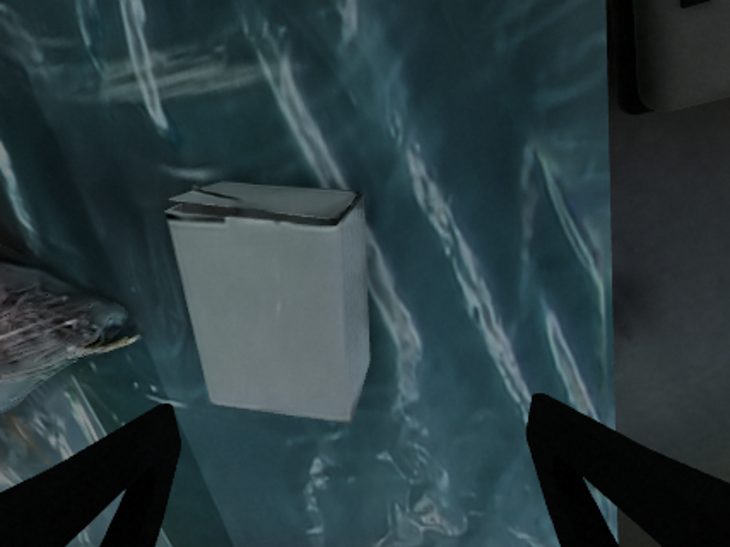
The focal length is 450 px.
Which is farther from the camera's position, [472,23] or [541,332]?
[541,332]

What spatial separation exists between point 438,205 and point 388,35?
0.086m

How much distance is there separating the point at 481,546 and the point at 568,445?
303 mm

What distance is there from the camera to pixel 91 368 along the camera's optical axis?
1.113ft

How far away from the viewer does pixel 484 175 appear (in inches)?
9.10

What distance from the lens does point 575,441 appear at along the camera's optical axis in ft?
0.302

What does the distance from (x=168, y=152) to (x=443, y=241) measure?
0.164m

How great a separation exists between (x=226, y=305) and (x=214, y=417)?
155mm

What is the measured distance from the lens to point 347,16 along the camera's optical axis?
212mm

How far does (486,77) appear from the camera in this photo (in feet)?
0.699

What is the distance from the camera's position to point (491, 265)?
250 millimetres

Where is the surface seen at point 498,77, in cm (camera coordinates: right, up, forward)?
(6.2, 9.1, 21.2)

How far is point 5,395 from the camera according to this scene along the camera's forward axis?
308 millimetres

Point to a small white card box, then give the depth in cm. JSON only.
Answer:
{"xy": [305, 276], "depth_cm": 20.7}

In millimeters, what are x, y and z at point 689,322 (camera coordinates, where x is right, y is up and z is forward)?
(706, -106, 1003)

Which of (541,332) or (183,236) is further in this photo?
(541,332)

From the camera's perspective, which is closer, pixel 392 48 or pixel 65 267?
pixel 392 48

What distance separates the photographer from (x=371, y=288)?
269 millimetres
